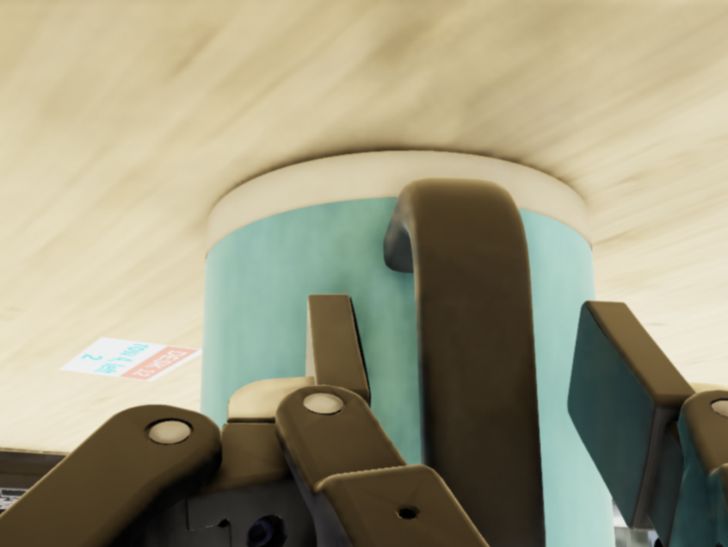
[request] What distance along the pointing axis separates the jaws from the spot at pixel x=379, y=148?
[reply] 1.6 in
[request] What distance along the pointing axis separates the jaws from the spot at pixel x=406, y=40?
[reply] 0.5 in
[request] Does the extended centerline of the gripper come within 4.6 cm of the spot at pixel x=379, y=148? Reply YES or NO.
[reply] YES
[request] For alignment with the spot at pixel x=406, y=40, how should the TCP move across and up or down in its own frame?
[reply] 0.4 in to the left, then 1.9 in up
